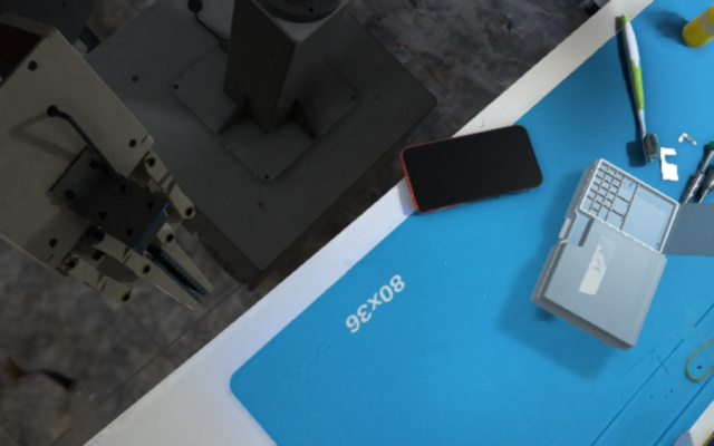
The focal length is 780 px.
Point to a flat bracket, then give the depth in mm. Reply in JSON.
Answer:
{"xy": [671, 171], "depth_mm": 909}

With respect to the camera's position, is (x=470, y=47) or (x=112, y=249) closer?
(x=112, y=249)

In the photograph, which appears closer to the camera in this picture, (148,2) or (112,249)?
(112,249)

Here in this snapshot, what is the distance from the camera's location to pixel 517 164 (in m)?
0.856

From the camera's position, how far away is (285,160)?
4.691ft

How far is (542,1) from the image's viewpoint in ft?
6.614

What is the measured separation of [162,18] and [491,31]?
0.873 meters

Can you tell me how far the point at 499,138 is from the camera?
0.861 meters

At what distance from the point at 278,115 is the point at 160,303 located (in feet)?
1.701

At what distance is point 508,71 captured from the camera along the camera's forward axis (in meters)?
1.943

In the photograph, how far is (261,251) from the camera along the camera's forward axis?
1390 millimetres

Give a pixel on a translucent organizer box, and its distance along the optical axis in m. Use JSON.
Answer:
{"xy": [607, 259], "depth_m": 0.822}

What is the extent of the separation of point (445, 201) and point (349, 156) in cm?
65.8

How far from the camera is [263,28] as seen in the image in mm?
1120

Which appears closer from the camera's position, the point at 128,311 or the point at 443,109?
the point at 128,311

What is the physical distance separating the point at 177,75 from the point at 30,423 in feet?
2.423

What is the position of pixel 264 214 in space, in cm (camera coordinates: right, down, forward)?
(-16.7, -1.5, 140.7)

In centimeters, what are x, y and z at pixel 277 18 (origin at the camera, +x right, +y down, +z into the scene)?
(-10.9, -27.9, 105.7)

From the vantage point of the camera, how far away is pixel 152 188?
0.444 meters
